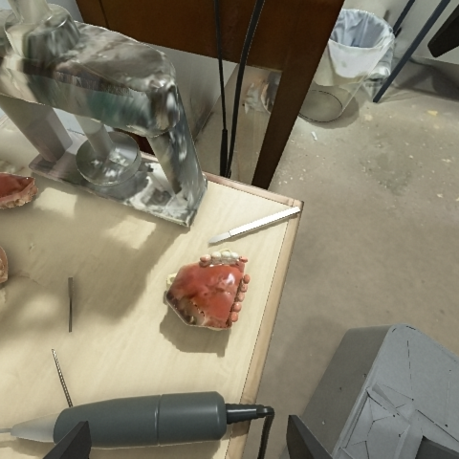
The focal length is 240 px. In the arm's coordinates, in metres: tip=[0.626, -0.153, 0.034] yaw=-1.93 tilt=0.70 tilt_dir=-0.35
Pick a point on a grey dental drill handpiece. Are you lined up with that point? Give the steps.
Grey dental drill handpiece: pixel (167, 409)
Spot straight below the gripper: (195, 393)
Offset right in the picture ≈ -0.017 m
Offset up in the picture ≈ -0.006 m
Picture right, in the arm's axes = (cos(yaw), sin(yaw)) = (cos(-1.93), sin(-1.93)) = (-0.352, -0.936)
Picture up, in the arm's axes = (-sin(yaw), cos(yaw)) = (0.936, -0.352)
Move = offset right × picture right + offset up × picture up = -0.017 × (-0.352, -0.936) + (-0.006) × (0.936, -0.352) = (0.000, 0.018) m
Goal = tip + move = (0.626, -0.153) + (0.000, 0.018) = (0.626, -0.135) m
Length of the move = √(0.000² + 0.018²) = 0.018 m
Lined up (within 0.02 m)? 0.018 < 0.02, so yes
